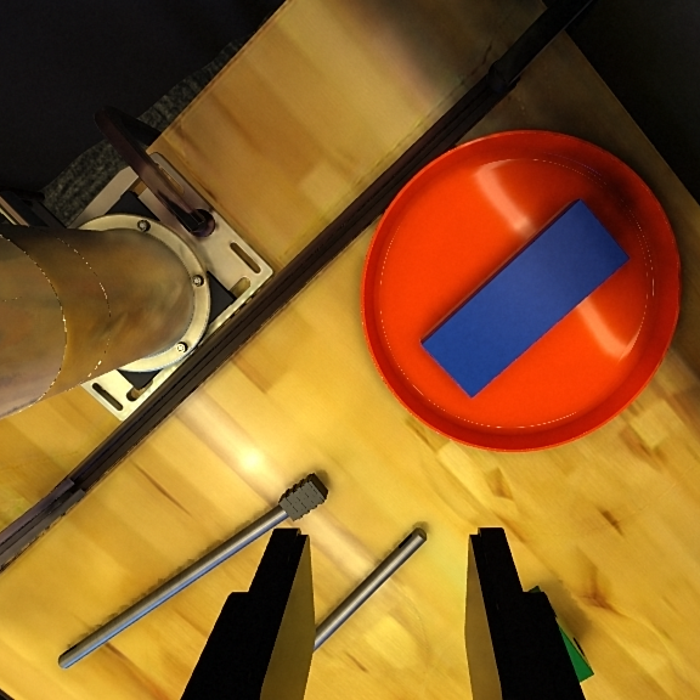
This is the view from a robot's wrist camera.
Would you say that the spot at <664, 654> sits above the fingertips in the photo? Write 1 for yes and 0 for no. 0.
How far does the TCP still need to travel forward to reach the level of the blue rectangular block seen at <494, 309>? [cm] About 27.0 cm.
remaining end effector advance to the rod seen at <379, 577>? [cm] About 26.5 cm.
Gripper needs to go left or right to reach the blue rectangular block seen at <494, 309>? Right.
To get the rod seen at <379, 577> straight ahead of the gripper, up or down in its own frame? Down.
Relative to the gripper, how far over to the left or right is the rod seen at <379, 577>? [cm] 1.9 cm left.
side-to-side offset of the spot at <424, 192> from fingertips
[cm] 1.9 cm right.
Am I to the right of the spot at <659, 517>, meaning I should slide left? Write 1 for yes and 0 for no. 0
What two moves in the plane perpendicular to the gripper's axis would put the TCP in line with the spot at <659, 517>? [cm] 23.6 cm right; 18.9 cm down.
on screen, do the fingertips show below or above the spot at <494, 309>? Below.
